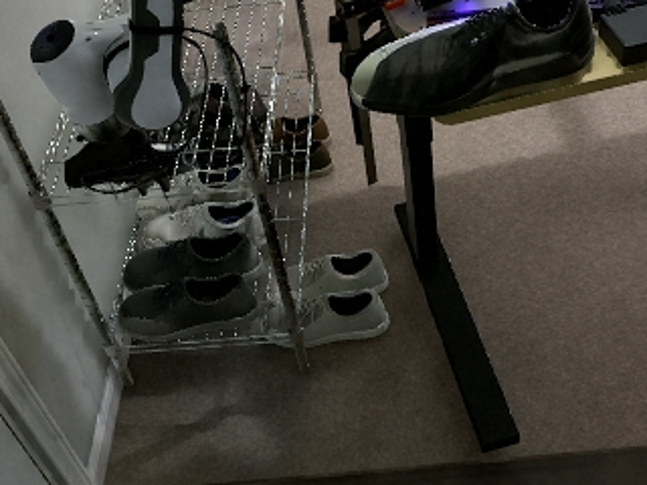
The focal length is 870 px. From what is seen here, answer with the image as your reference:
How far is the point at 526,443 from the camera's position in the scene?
1.72m

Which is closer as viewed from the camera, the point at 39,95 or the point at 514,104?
the point at 514,104

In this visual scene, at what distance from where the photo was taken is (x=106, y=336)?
1817 millimetres

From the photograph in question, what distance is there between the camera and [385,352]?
1.92 m

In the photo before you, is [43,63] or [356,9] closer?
[43,63]

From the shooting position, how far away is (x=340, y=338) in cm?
194.6

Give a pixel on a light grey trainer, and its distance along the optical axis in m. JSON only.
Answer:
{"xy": [348, 308], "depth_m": 1.971}

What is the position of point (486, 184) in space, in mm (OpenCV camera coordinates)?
(422, -149, 2227)

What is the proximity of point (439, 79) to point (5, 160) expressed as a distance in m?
0.81

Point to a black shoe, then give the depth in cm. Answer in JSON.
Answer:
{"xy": [427, 61], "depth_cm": 104.1}

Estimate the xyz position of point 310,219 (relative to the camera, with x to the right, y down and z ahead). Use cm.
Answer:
(-3.2, -6.0, 222.5)

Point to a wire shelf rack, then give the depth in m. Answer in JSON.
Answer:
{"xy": [89, 302], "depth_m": 1.737}

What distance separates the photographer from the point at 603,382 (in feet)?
5.87

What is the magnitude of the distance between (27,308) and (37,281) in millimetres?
65

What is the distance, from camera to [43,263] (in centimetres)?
161.5

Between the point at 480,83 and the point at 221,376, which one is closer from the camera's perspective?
the point at 480,83

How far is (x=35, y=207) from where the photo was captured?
1543mm

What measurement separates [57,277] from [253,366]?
18.94 inches

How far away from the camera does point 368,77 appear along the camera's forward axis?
1.06 meters

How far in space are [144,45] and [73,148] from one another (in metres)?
0.79
